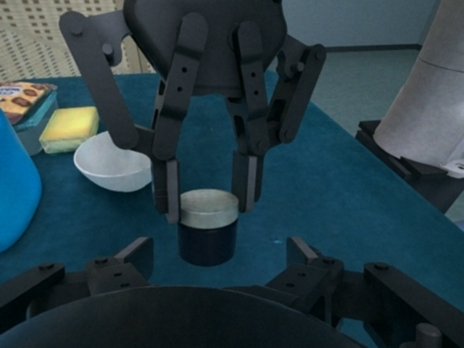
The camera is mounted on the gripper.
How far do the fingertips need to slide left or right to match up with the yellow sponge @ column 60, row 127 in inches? Left: 10.7 in
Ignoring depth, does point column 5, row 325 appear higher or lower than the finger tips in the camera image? Lower
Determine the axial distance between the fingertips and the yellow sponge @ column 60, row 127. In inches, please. Approx. 10.8 in
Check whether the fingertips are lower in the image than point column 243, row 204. Yes
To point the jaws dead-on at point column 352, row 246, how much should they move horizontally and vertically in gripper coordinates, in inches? Right: 5.7 in, down: 1.6 in
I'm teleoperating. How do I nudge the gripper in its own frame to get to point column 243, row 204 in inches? Right: 0.6 in, up: 1.1 in, forward: 0.3 in
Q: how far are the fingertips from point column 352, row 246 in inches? Approx. 8.1 in
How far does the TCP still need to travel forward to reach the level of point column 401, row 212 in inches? Approx. 7.3 in
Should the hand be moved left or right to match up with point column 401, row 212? Right
